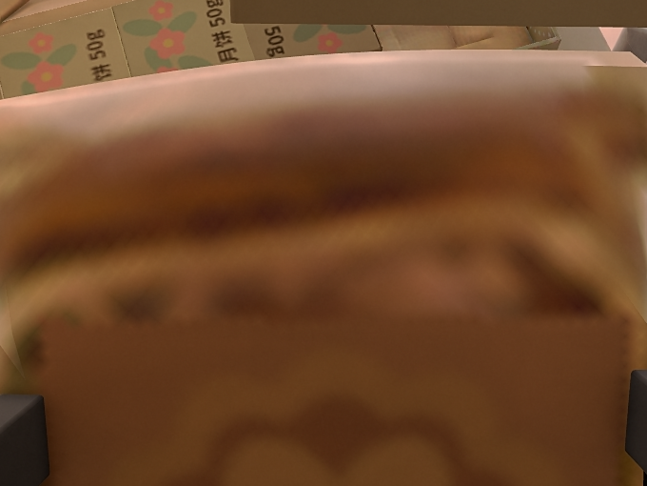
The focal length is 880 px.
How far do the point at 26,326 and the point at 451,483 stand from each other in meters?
0.05

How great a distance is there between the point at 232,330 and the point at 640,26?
12.5cm

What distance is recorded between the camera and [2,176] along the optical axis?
4.13 inches

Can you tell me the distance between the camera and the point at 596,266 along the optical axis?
3.62 inches

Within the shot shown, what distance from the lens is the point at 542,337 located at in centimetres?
9.3

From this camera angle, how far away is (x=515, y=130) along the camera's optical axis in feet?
0.33

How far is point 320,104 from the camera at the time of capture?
4.10 inches

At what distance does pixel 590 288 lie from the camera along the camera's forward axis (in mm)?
92

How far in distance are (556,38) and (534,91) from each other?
535 mm

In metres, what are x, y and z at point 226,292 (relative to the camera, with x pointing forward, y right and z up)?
(0.093, -0.010, -0.005)

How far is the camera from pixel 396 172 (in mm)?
97

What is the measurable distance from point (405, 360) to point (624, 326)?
0.02 m

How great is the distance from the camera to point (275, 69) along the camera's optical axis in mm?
112

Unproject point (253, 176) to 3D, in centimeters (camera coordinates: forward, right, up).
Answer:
(9.7, -0.8, 0.7)

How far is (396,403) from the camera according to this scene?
0.312 ft

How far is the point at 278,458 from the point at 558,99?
0.05 m

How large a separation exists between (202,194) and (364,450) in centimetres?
3.3

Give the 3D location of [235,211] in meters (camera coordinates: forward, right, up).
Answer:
(0.095, -0.009, 0.003)
